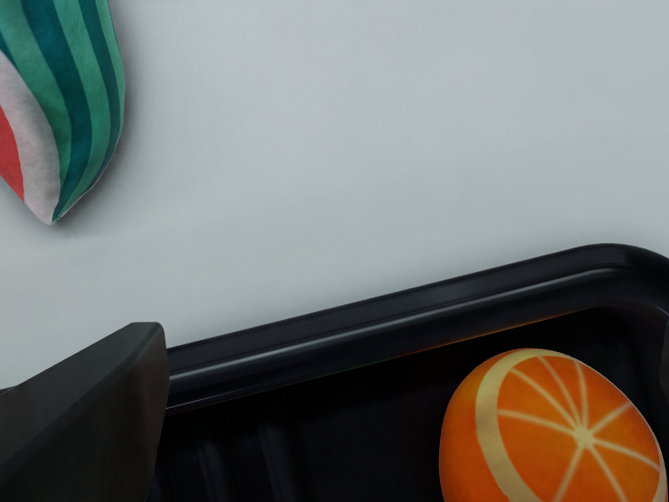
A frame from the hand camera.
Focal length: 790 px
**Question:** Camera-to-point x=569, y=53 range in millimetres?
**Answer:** The depth is 232 mm.

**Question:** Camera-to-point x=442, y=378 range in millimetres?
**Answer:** The depth is 223 mm.

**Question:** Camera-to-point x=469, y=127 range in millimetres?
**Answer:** The depth is 228 mm.

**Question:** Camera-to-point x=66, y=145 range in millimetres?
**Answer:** The depth is 188 mm.

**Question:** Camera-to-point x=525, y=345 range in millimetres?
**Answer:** The depth is 225 mm.

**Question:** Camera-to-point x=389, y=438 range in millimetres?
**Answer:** The depth is 220 mm.

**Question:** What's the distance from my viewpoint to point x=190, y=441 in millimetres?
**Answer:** Around 215 mm.

